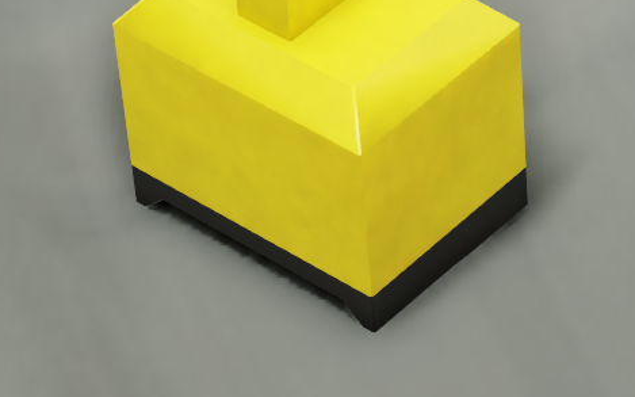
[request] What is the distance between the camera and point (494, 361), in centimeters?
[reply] Approx. 56.5 centimeters.
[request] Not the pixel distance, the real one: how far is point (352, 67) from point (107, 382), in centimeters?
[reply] Approx. 5.6 centimeters.
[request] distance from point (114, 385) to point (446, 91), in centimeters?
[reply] Approx. 6.1 centimeters.
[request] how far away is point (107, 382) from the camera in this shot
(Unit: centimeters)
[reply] Approx. 56.5 centimeters.
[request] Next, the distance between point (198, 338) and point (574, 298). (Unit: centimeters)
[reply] Approx. 5.3 centimeters.
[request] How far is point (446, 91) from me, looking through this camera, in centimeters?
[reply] Approx. 55.8 centimeters.
